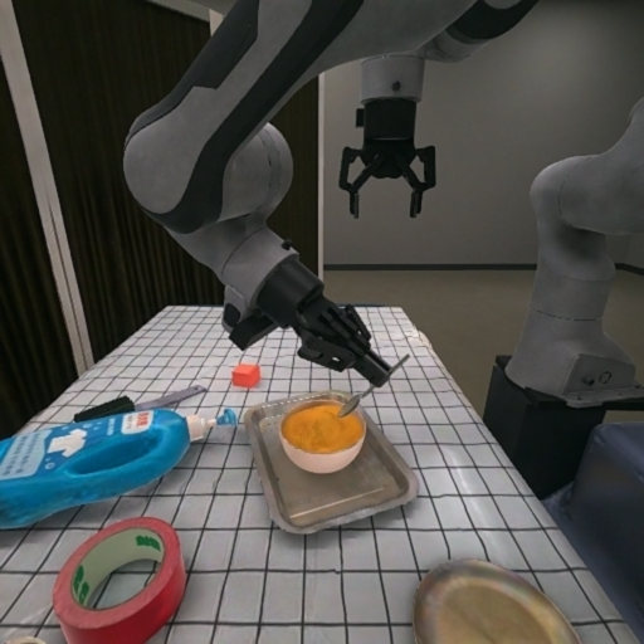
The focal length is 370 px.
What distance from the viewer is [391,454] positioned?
0.493m

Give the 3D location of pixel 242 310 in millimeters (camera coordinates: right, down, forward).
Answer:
(-95, -14, 437)

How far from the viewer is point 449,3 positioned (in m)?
0.253

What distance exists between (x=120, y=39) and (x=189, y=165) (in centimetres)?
86.8

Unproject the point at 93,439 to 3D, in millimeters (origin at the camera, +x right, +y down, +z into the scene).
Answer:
(-279, 144, 450)

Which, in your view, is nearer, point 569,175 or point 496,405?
point 569,175

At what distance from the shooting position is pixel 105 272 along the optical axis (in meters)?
0.968

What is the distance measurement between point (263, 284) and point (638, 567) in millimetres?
595

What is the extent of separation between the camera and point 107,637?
0.940 ft

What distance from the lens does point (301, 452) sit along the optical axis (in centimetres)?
44.0

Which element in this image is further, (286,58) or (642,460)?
(642,460)

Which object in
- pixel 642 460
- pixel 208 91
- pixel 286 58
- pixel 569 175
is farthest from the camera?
pixel 569 175

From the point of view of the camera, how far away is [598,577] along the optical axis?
52.0 centimetres

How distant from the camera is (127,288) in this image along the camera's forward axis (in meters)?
1.023

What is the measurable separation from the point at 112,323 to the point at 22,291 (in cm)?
21.8

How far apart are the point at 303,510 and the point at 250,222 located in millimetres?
337

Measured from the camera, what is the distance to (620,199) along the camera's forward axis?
1.555 ft
